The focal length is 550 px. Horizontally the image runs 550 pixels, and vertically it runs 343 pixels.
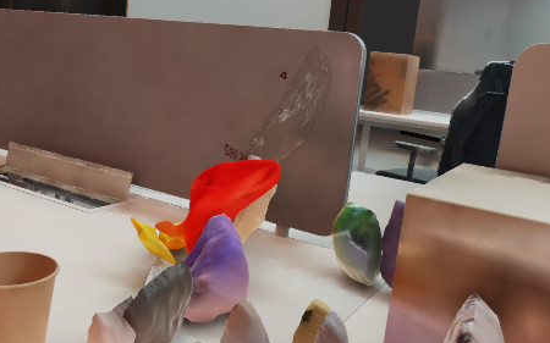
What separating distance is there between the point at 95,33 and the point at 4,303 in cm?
77.0

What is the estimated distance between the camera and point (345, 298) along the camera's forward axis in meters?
0.711

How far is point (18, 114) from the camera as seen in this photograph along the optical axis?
122.1 cm

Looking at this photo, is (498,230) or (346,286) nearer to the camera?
(498,230)

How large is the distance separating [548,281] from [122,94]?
0.820 metres

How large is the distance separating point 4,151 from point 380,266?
3.382 feet

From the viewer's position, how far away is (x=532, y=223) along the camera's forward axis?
0.480 metres

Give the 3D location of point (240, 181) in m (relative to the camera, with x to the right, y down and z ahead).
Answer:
(-0.046, 0.013, 0.725)

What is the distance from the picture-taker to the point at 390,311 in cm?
55.1

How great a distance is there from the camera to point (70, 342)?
1.739ft

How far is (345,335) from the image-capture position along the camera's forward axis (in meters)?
0.389

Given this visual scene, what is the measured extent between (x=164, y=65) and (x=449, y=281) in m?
0.670

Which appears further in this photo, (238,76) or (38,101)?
(38,101)

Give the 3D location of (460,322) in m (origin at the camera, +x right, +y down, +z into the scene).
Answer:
(0.145, 0.118, 0.441)

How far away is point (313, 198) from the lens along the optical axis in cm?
88.7

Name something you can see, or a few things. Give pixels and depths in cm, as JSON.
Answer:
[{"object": "green packet", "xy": [364, 228], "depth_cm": 73.4}, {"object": "red cloth", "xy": [241, 186], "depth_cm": 71.7}, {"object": "beige cable box lid", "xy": [78, 173], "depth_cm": 109.5}]

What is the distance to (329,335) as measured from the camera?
0.384 metres

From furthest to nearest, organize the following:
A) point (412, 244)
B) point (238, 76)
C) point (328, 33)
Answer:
point (238, 76), point (328, 33), point (412, 244)
